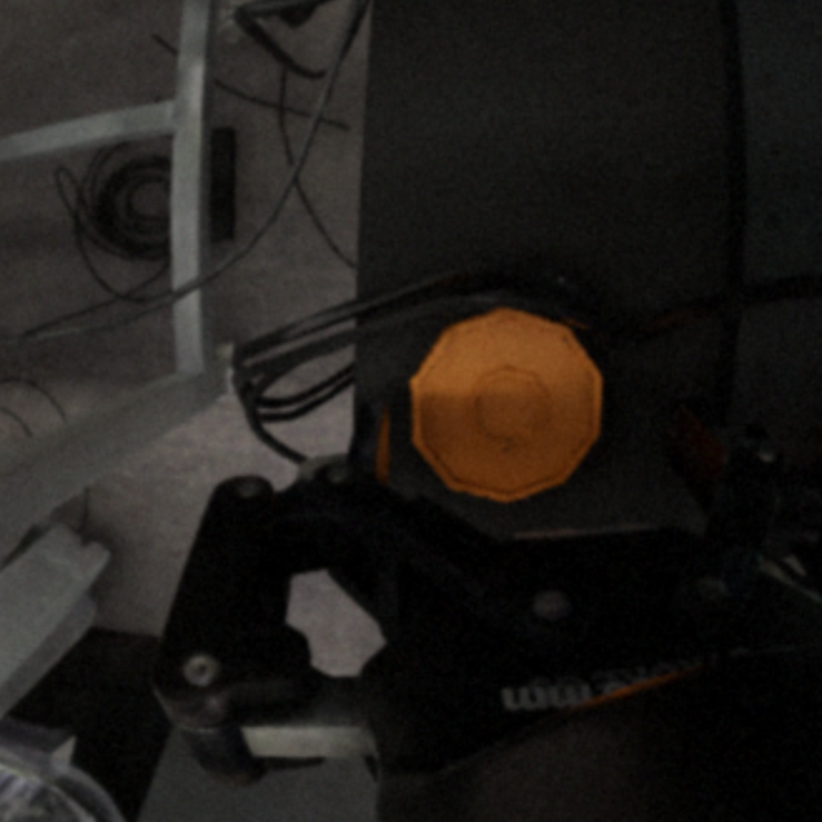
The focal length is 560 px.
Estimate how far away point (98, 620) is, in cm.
102.8
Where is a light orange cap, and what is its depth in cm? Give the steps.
Position in the image: (532, 399)
Opposite edges: (411, 405), (600, 405)
Apparent size = 600 - 411 = 189 px
Physical size ≈ 6.1 cm
Distance from the camera = focal length · physical size / apparent size = 560 · 6.1 / 189 = 18.1 cm
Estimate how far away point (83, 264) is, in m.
0.913
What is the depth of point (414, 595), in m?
0.098
